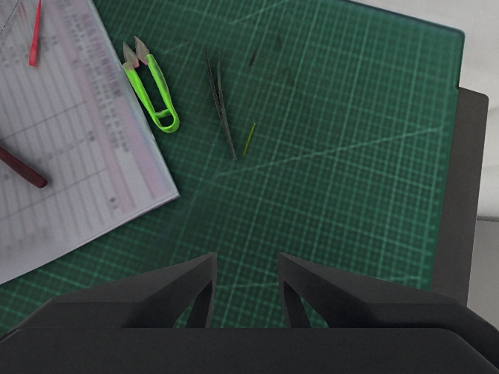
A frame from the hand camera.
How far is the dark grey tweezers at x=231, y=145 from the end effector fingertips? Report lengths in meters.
0.088 m
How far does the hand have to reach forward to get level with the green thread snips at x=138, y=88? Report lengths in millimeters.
69 mm
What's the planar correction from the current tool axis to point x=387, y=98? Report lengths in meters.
right 0.124 m, up 0.105 m
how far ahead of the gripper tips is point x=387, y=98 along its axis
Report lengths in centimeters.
8.0 cm
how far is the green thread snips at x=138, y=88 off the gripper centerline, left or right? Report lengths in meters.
left 0.089 m
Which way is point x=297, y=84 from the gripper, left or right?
right
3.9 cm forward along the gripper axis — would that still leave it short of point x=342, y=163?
yes
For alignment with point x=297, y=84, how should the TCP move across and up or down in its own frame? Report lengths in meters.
right 0.046 m, up 0.117 m
